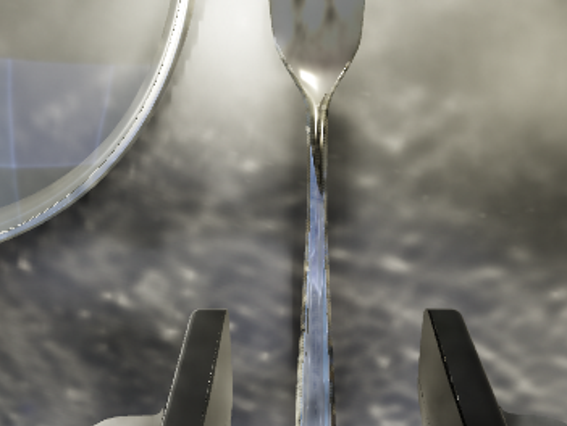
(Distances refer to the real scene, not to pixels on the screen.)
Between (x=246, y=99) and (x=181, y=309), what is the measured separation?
6.4 centimetres

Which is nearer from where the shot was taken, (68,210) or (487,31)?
(487,31)

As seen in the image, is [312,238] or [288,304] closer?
[312,238]

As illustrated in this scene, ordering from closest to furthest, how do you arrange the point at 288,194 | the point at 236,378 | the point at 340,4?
1. the point at 340,4
2. the point at 288,194
3. the point at 236,378

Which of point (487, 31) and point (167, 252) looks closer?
point (487, 31)

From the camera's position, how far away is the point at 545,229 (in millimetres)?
166

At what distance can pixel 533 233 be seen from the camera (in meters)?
0.17

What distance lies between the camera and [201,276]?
175 mm

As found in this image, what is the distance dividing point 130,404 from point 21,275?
2.02 inches

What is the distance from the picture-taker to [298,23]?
0.461 ft

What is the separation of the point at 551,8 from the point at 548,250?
0.06 metres

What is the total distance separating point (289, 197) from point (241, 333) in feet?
0.15

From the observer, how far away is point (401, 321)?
0.18 meters

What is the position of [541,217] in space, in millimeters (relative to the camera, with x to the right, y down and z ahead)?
(68, 1, 165)

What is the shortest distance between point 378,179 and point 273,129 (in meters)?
0.03

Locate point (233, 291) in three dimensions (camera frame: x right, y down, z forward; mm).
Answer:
(-14, 22, 177)

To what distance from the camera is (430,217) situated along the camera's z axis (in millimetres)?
166

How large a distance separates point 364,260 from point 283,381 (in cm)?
4.7

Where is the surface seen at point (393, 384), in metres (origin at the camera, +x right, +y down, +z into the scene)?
(0.033, 0.051, 0.189)

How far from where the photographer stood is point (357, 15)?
0.460 feet

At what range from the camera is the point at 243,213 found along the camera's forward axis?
167 millimetres

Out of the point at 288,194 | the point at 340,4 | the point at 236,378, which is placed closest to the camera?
the point at 340,4

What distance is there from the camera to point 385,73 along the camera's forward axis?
0.15 metres
